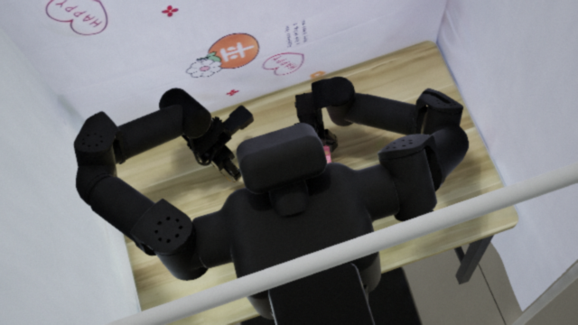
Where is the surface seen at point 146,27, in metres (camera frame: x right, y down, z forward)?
(-0.318, -0.301, 1.550)

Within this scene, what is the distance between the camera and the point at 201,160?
5.639ft

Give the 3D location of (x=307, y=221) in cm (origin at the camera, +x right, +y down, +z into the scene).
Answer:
(3.3, 10.4, 122.5)

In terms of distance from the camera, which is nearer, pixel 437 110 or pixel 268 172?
pixel 268 172

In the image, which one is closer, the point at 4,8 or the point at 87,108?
the point at 4,8

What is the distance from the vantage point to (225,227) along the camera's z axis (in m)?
1.26

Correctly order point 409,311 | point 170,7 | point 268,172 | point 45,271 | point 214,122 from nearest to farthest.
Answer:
point 268,172, point 45,271, point 170,7, point 214,122, point 409,311

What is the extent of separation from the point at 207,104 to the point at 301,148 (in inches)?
32.68

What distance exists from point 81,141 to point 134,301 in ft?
1.81

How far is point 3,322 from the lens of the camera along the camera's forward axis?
3.352 feet

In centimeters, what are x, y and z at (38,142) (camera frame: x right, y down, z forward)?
(-52.4, -4.3, 145.2)

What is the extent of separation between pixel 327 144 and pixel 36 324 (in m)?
0.92

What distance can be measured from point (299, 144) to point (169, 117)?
0.48m

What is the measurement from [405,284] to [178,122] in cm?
107.7

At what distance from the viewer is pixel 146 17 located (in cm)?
152.2

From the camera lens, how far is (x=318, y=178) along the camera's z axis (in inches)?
49.60

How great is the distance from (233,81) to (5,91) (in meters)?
0.66

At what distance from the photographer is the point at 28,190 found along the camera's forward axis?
1.30 metres

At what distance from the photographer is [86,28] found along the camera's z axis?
1504 millimetres

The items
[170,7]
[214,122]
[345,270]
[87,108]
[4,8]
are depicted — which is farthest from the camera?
[87,108]

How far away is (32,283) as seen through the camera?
1169 mm

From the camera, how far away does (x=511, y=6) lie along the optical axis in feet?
4.65

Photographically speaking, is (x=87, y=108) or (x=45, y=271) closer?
(x=45, y=271)
